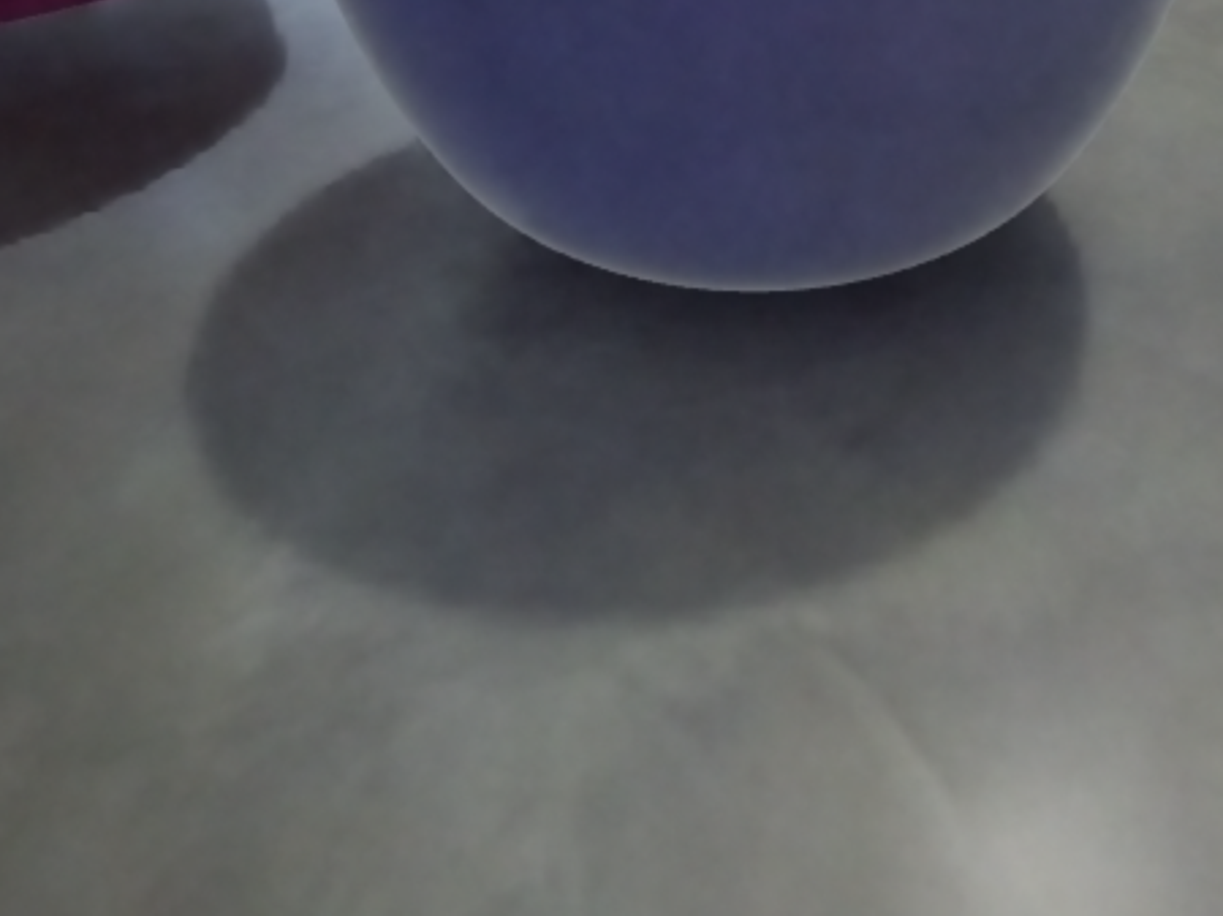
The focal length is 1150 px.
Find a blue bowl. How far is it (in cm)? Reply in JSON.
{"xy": [634, 69], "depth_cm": 14.2}
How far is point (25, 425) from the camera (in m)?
0.183
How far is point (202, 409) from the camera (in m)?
0.185
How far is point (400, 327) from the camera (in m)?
0.202
